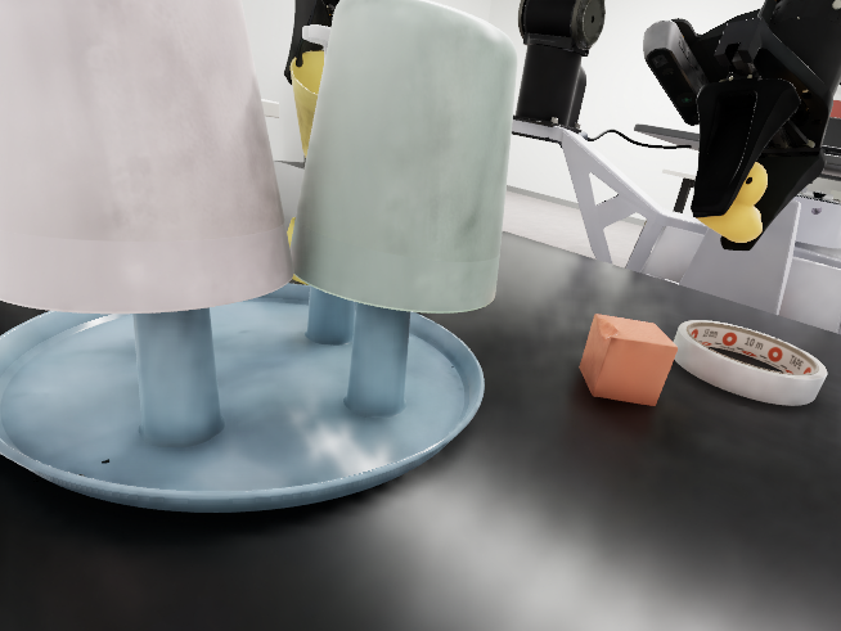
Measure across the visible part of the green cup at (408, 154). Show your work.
Physical size ≈ 6.1 cm
Endpoints: (308, 143), (507, 165)
Apparent size = sqrt((507 - 308)^2 + (165 - 143)^2) = 200 px
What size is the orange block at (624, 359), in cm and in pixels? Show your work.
Physical size ≈ 4.6 cm
Endpoints: (583, 353), (669, 367)
Apparent size = sqrt((669 - 583)^2 + (367 - 353)^2) = 87 px
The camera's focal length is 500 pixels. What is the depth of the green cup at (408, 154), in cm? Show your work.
Depth = focal length * physical size / apparent size = 500 * 6.1 / 200 = 15.2 cm
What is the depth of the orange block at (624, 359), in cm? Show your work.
Depth = focal length * physical size / apparent size = 500 * 4.6 / 87 = 26.4 cm
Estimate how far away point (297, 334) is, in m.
0.25
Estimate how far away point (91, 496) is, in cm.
13.9
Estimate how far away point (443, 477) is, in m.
0.18
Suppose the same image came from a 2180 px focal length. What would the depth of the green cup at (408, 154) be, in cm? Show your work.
Depth = focal length * physical size / apparent size = 2180 * 6.1 / 200 = 66.5 cm
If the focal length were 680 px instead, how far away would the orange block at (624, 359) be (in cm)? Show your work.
Depth = focal length * physical size / apparent size = 680 * 4.6 / 87 = 36.0 cm
